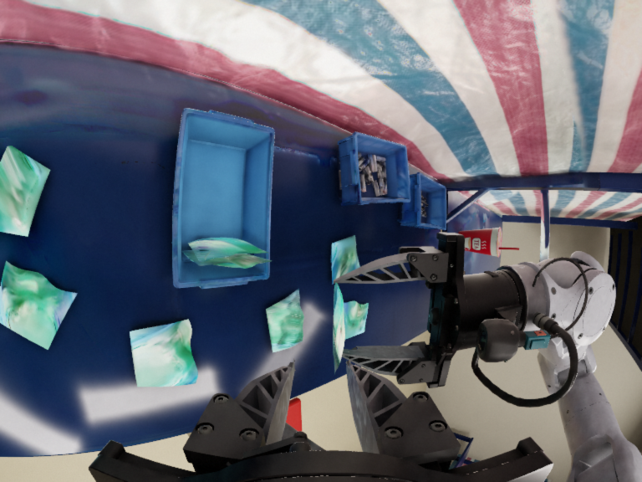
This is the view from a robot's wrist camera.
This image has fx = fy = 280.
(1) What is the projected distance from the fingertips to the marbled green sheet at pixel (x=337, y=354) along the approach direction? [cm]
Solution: 4.2 centimetres.
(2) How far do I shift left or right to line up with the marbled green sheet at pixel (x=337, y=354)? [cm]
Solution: Right 1.2 centimetres.
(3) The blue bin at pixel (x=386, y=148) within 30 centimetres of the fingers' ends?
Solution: No.
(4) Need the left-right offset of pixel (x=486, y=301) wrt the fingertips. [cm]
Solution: Right 13.3 centimetres.
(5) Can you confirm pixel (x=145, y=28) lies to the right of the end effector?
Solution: No.
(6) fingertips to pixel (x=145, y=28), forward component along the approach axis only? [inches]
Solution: 1.2 inches.
